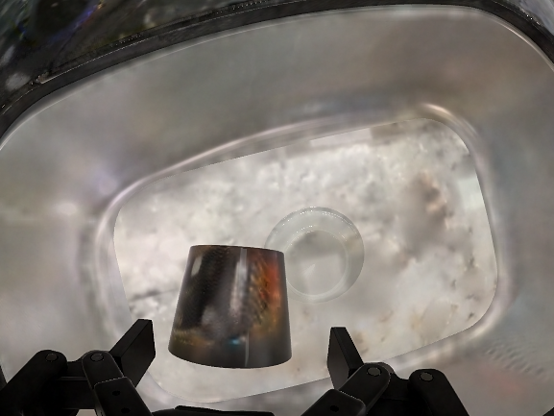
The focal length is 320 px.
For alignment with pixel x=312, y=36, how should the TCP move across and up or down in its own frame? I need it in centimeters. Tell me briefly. Shift 4.1 centimeters right and 16.9 centimeters up.
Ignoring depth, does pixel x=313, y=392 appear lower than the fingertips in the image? Yes.
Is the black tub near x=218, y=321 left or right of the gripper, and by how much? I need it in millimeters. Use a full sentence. The lateral offset of the black tub near x=218, y=321 from the gripper fingertips is 18 millimeters left.
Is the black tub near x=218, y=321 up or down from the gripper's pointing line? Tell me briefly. The gripper should go down.
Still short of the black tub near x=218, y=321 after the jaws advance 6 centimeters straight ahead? No
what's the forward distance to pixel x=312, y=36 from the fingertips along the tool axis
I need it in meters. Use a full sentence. For the fingertips to be even with pixel x=312, y=36, the arm must advance 0.044 meters.
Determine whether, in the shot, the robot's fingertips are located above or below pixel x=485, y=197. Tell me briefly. The robot's fingertips appear below pixel x=485, y=197 in the shot.
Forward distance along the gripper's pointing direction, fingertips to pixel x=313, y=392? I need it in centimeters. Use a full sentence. The axial distance from the jaws to pixel x=313, y=392 is 10.2 centimeters.
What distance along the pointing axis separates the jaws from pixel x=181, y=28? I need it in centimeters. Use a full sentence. Only counting the approach direction, pixel x=181, y=28 is forward of the fingertip plane by 1.2 centimeters.
